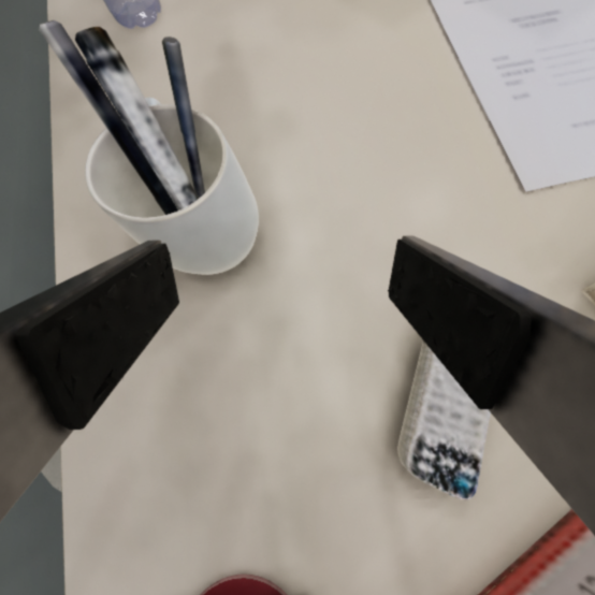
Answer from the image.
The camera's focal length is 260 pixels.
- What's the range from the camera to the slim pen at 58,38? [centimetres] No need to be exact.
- 12 centimetres
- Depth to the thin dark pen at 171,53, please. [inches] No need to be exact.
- 5 inches
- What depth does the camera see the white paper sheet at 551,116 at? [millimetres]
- 268 millimetres
